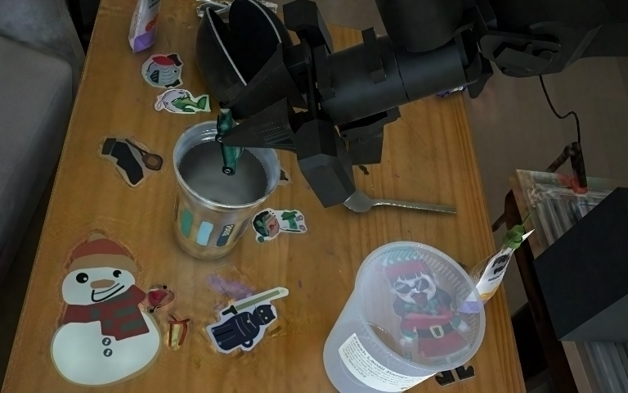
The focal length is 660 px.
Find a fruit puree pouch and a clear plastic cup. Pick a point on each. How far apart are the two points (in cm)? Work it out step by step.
Fruit puree pouch: pixel (145, 29), depth ≈ 77.8 cm
Clear plastic cup: pixel (398, 293), depth ≈ 63.4 cm
Difference across the image ≈ 40.5 cm
Depth difference = 77.8 − 63.4 = 14.4 cm
Straight-line distance = √(difference across the image² + depth difference²) = √(40.5² + 14.4²) = 43.0 cm
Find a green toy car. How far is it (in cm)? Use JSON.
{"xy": [228, 124], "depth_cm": 54.2}
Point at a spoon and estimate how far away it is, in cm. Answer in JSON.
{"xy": [363, 204], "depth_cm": 76.6}
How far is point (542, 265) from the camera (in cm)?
107.0
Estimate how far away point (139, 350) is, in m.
0.595
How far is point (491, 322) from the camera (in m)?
0.727
